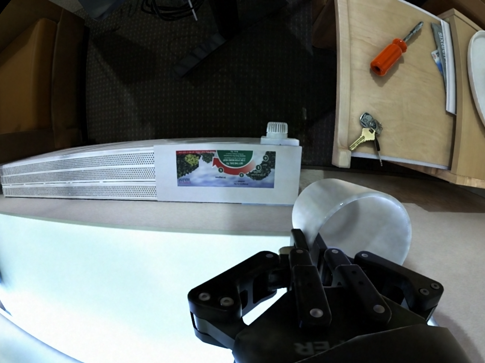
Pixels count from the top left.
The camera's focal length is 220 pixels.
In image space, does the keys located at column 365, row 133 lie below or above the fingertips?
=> above
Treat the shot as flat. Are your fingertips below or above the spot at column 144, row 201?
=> below
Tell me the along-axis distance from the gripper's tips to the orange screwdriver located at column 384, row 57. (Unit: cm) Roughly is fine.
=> 16 centimeters
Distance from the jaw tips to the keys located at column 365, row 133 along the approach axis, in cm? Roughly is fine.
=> 19 centimeters
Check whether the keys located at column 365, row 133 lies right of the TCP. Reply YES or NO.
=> YES
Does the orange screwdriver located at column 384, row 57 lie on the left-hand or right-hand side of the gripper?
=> right
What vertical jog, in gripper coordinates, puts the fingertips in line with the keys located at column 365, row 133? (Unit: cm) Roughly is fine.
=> 10 centimeters up
